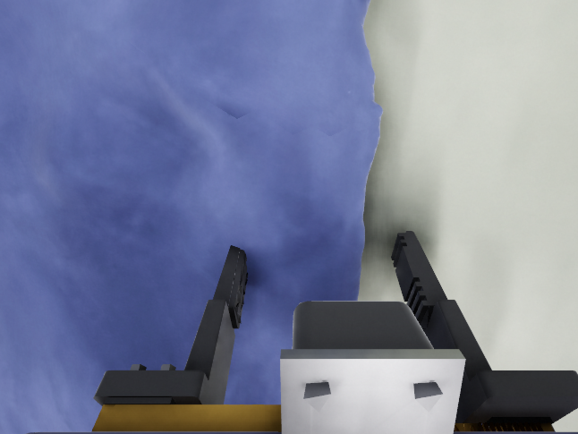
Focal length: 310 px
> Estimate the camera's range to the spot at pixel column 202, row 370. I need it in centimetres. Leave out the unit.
8.8
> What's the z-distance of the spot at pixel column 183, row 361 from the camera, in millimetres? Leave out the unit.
160
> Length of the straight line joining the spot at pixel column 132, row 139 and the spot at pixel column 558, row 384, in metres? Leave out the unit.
0.162
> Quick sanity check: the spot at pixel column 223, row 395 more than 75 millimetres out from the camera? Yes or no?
yes
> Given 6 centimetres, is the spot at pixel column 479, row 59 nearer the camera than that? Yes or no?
no
